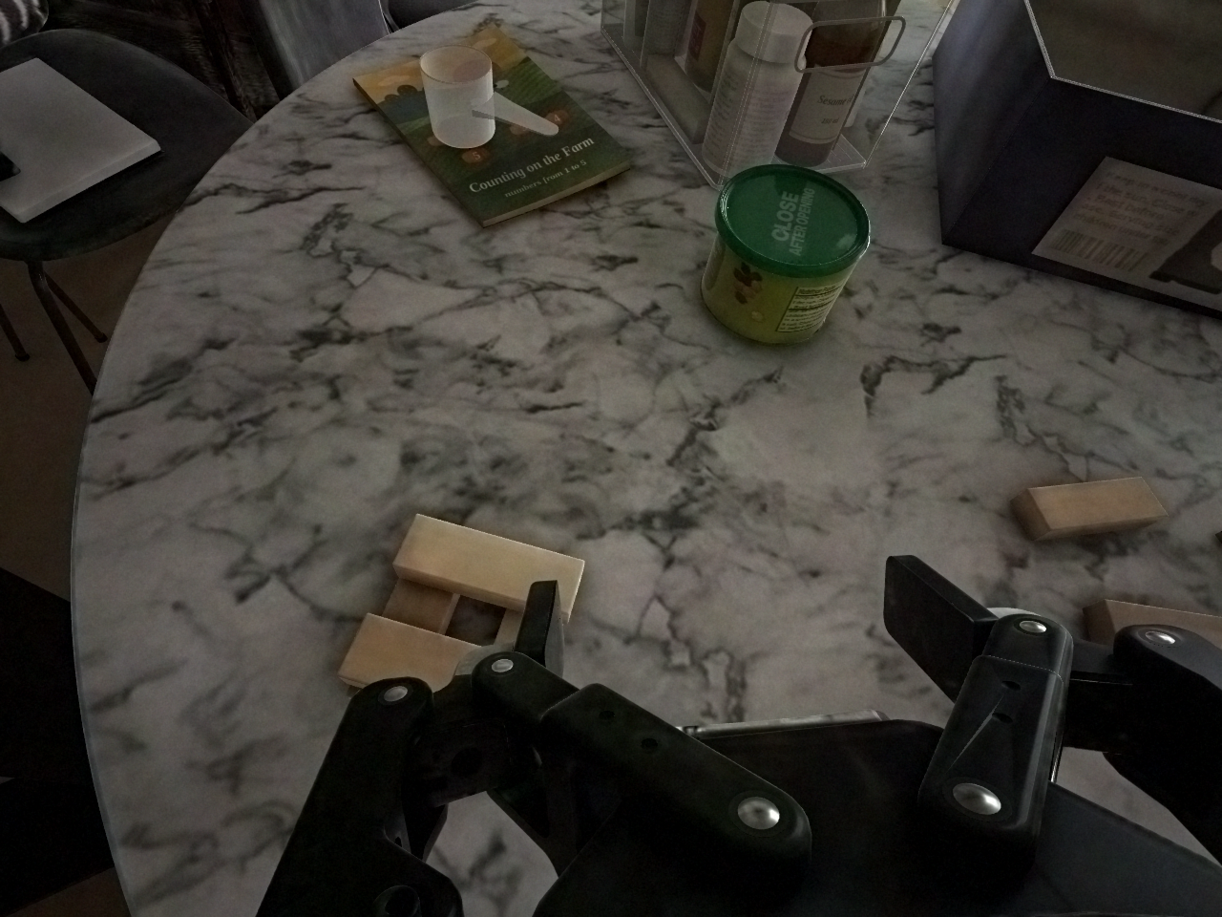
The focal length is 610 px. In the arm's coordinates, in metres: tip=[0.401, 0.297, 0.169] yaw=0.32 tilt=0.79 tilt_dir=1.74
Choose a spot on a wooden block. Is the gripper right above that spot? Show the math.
Wooden block: pixel (515, 566)
Where the gripper would land: (647, 667)
Gap right in the picture ≈ -0.059 m
Gap up in the picture ≈ 0.036 m
Picture right, in the arm's axes = (cos(yaw), sin(yaw)) = (cos(0.32), sin(0.32)) = (0.949, 0.315)
Picture up, in the arm's axes = (-sin(yaw), cos(yaw)) = (-0.315, 0.949)
Move = gap right × picture right + gap up × picture up = -0.059 × (0.949, 0.315) + 0.036 × (-0.315, 0.949) = (-0.067, 0.016) m
New position = tip + move = (0.401, 0.297) + (-0.067, 0.016) = (0.334, 0.313) m
Length of the move = √((-0.067)² + 0.016²) = 0.069 m
Lined up (within 0.02 m)? 0.069 ≥ 0.02, so no
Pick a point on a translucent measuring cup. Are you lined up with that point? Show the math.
Translucent measuring cup: pixel (466, 119)
Where the gripper would land: (647, 667)
Gap right in the picture ≈ -0.095 m
Gap up in the picture ≈ 0.357 m
Picture right, in the arm's axes = (cos(yaw), sin(yaw)) = (cos(0.32), sin(0.32)) = (0.949, 0.315)
Picture up, in the arm's axes = (-sin(yaw), cos(yaw)) = (-0.315, 0.949)
Move = gap right × picture right + gap up × picture up = -0.095 × (0.949, 0.315) + 0.357 × (-0.315, 0.949) = (-0.203, 0.309) m
New position = tip + move = (0.401, 0.297) + (-0.203, 0.309) = (0.198, 0.606) m
Length of the move = √((-0.203)² + 0.309²) = 0.370 m
Lined up (within 0.02 m)? 0.370 ≥ 0.02, so no
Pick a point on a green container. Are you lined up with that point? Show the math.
Green container: pixel (811, 213)
Where the gripper would land: (647, 667)
Gap right in the picture ≈ 0.106 m
Gap up in the picture ≈ 0.230 m
Picture right, in the arm's axes = (cos(yaw), sin(yaw)) = (cos(0.32), sin(0.32)) = (0.949, 0.315)
Picture up, in the arm's axes = (-sin(yaw), cos(yaw)) = (-0.315, 0.949)
Move = gap right × picture right + gap up × picture up = 0.106 × (0.949, 0.315) + 0.230 × (-0.315, 0.949) = (0.028, 0.252) m
New position = tip + move = (0.401, 0.297) + (0.028, 0.252) = (0.429, 0.549) m
Length of the move = √(0.028² + 0.252²) = 0.254 m
Lined up (within 0.02 m)? 0.254 ≥ 0.02, so no
